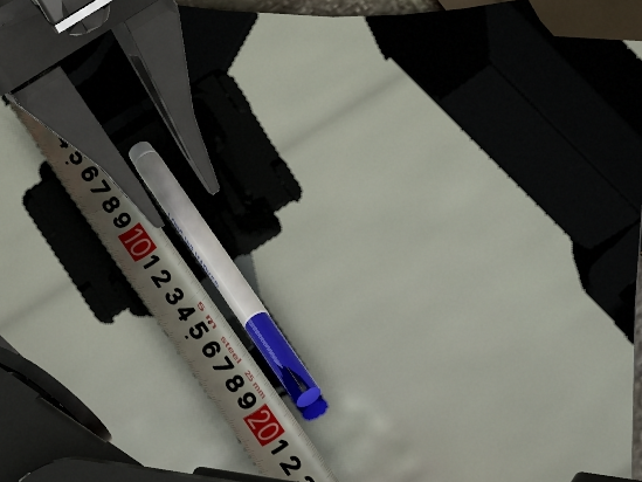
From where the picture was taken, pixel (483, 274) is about 98.0 cm away.
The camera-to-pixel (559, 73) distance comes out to 101.6 cm.
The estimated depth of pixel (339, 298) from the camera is 98.8 cm.
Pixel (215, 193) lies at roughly 102.4 cm from the camera.
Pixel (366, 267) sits 99.2 cm from the camera.
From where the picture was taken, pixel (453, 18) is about 103.9 cm away.
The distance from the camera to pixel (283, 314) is 99.1 cm.
